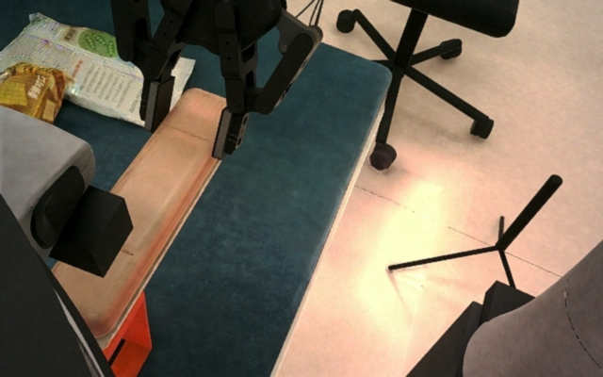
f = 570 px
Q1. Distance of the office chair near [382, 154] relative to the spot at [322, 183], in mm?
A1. about 972 millimetres

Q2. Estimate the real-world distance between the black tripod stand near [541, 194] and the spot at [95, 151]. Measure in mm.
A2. about 899 millimetres

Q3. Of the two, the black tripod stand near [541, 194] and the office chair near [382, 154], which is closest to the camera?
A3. the black tripod stand

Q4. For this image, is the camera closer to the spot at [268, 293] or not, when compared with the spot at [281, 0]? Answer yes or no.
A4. no

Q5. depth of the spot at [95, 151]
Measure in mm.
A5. about 590 millimetres

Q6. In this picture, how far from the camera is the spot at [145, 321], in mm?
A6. about 432 millimetres

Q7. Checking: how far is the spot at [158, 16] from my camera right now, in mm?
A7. about 738 millimetres

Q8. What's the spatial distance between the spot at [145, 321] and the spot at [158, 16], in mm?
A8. about 451 millimetres

